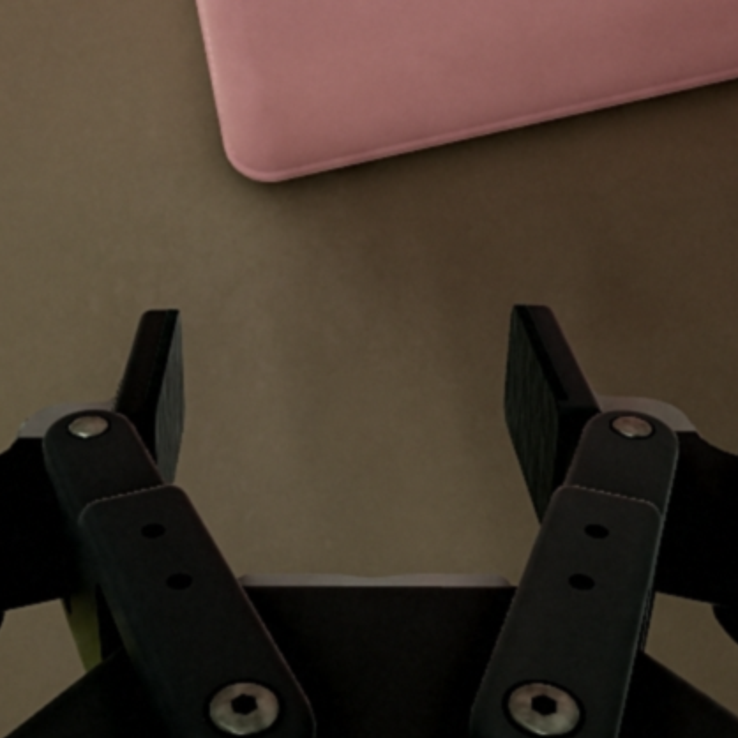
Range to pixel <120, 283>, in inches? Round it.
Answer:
about 12 inches
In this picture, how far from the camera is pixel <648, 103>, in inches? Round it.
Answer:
about 12 inches
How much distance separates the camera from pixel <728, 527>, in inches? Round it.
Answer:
about 6 inches
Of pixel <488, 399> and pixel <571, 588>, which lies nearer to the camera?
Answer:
pixel <571, 588>
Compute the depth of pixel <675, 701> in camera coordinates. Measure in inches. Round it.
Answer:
about 4 inches
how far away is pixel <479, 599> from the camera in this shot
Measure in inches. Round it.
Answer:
about 5 inches
